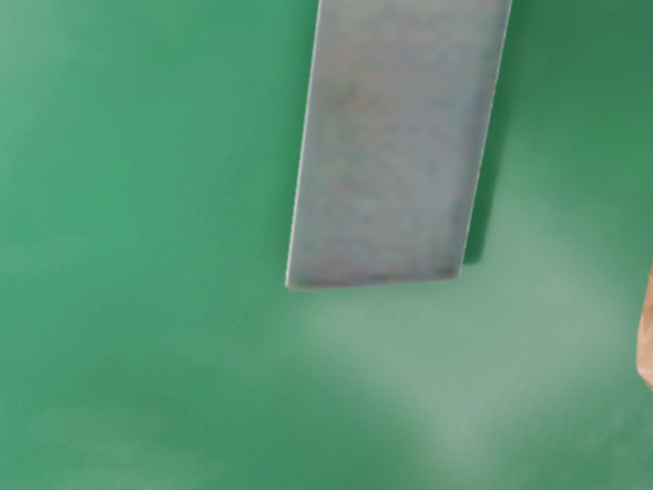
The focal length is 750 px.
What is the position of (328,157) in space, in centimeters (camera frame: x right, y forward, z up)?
(0.0, 14.2, 1.7)

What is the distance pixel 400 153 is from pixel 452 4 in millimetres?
29

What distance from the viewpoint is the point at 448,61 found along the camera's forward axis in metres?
0.132

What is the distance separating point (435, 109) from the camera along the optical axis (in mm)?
137

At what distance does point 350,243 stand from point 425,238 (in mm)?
15

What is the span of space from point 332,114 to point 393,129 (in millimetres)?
12

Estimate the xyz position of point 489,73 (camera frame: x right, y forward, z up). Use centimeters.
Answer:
(2.9, 13.4, 3.1)

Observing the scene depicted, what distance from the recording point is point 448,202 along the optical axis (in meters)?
0.147

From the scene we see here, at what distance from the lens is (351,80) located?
13.4cm

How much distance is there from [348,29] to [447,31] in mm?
17

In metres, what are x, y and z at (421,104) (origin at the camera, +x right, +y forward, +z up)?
(0.017, 0.137, 0.026)

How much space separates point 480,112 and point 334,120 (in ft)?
0.088

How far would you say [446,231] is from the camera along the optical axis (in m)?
0.151

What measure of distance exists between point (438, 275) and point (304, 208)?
0.032m

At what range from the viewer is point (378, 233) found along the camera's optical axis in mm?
151

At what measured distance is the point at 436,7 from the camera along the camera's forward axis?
127mm

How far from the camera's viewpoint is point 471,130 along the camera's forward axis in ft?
0.457

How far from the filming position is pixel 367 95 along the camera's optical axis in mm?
136
